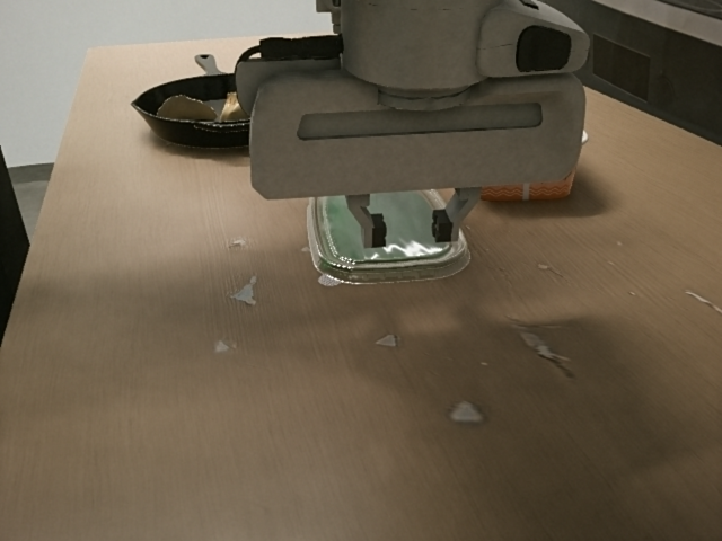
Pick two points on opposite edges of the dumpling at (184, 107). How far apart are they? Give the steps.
Real size ≈ 5.9 cm
Opposite edges: (160, 107), (210, 107)
Apparent size = 210 - 160 = 50 px
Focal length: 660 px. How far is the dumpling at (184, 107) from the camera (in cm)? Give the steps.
Distance from the camera = focal length · real size / apparent size = 660 · 5.9 / 50 = 77.9 cm
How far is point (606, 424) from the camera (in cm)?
35.1
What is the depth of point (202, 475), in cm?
32.4
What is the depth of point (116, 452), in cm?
33.7
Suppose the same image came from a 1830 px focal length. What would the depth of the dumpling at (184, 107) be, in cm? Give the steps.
Distance from the camera = focal length · real size / apparent size = 1830 · 5.9 / 50 = 215.9 cm
